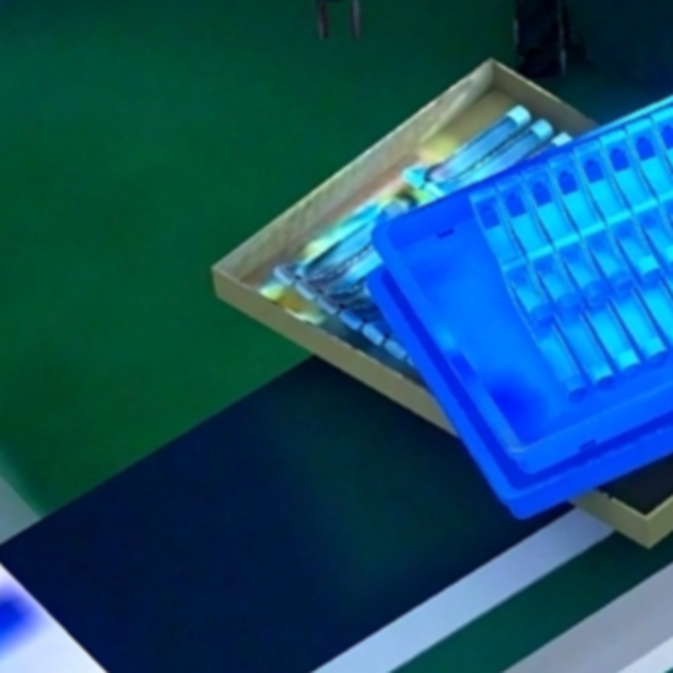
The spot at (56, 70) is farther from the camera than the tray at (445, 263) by 1.49m.
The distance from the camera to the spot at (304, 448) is 4.37m.
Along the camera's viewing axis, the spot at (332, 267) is 4.42m out.
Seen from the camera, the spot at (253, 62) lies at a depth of 5.76m.
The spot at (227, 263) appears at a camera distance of 4.39m.
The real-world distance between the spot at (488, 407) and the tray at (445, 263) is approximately 0.22m.
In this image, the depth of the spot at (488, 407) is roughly 4.13m.
